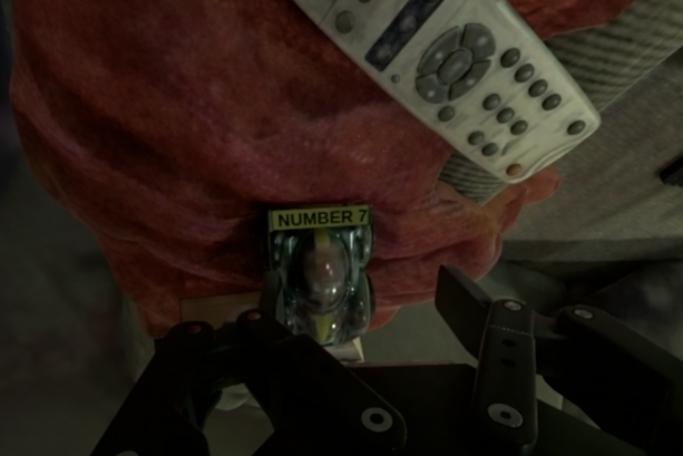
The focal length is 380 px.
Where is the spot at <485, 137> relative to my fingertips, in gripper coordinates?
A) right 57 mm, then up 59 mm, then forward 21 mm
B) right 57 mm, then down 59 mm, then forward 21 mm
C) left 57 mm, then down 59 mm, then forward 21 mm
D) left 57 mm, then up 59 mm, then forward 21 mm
A

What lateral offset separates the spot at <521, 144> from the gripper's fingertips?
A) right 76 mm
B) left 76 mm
A

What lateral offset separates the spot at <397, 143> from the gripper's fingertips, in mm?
Right 20 mm

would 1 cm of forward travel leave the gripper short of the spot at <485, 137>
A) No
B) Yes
B

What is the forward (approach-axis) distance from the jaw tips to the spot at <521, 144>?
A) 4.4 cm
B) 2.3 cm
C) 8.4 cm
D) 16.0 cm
B

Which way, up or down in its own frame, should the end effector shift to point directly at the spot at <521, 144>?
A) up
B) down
A

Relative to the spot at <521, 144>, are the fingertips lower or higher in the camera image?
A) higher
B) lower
B

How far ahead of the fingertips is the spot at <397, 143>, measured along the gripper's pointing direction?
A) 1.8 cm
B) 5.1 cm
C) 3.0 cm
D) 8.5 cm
C

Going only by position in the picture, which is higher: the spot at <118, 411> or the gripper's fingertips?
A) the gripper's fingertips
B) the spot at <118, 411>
A

